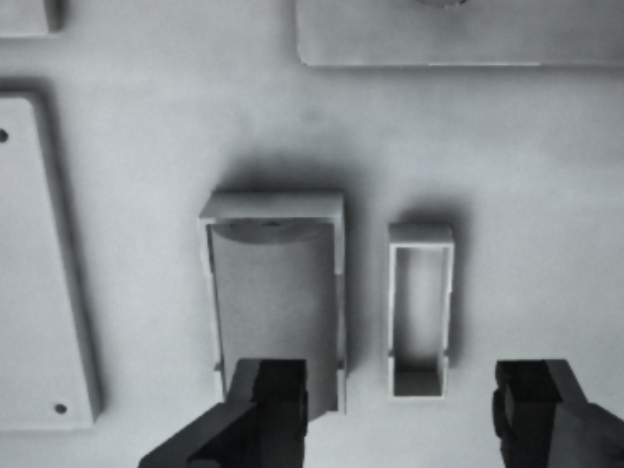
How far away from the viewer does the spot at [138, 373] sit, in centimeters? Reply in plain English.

About 22.5 centimeters.

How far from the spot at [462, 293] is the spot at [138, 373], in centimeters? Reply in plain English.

Around 11.0 centimeters, point to point.

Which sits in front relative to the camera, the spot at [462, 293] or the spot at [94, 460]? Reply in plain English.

The spot at [462, 293] is closer.

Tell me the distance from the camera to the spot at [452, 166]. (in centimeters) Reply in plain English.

Looks like 19.1 centimeters.

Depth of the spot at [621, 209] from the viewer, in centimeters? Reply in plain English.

Estimated at 19.3 centimeters.

